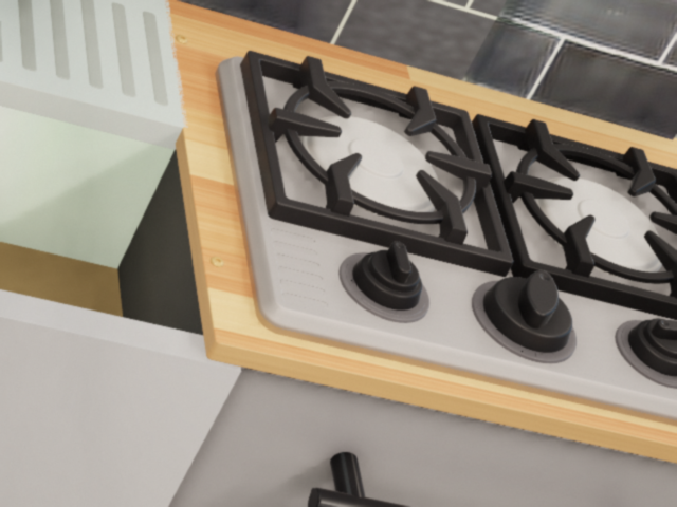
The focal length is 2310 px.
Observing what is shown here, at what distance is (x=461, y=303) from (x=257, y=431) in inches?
4.95

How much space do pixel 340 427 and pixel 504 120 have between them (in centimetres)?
28.7

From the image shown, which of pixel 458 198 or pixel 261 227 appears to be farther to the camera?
pixel 458 198

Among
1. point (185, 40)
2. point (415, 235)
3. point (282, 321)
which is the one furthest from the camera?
point (185, 40)

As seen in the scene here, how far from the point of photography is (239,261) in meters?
1.146

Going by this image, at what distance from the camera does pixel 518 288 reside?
1.186 meters

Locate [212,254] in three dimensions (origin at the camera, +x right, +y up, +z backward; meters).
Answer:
(-0.062, 0.000, -1.141)

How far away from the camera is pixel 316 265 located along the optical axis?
3.771ft

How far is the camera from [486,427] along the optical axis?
116.1 centimetres

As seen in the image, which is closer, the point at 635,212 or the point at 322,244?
the point at 322,244

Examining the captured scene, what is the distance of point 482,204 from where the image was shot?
4.083 ft

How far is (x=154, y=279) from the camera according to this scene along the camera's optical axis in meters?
1.205

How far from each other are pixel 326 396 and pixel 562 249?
0.193 m

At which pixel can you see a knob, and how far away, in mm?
[397, 288], 1141 mm

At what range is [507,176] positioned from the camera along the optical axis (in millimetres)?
1261

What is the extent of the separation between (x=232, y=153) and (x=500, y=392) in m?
0.191

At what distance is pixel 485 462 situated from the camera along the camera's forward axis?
3.863 ft

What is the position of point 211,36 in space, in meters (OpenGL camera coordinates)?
(-0.071, 0.122, -1.296)
